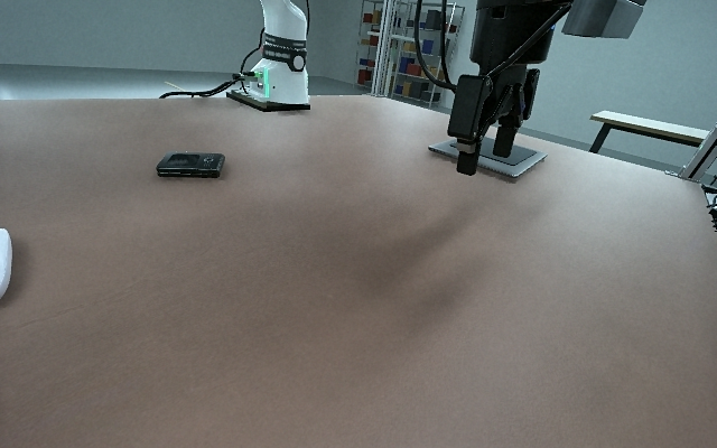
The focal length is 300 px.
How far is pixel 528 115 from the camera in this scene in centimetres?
38.4

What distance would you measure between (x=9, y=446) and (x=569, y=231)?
605 millimetres

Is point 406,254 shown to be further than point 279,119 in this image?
No

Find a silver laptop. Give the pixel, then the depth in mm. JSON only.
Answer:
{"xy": [525, 166], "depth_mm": 689}

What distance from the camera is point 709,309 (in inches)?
13.46

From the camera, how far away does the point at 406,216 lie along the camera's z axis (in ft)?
1.436

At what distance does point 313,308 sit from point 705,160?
44.54 inches

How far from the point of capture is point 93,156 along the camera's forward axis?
47.4 centimetres

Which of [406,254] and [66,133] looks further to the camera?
[66,133]

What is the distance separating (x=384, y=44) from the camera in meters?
1.334

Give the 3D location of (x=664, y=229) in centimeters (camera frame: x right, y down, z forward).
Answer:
(53.1, 0.9, 52.4)

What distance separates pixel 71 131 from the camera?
0.550m

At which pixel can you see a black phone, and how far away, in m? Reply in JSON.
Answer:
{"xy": [165, 168], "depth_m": 0.434}

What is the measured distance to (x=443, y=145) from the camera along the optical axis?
0.753 m

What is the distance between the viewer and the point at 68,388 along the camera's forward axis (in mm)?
187

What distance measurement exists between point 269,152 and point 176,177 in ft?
0.607

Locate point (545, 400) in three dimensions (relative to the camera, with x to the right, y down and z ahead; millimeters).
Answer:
(136, 129, 221)

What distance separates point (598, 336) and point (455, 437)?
19.0 cm
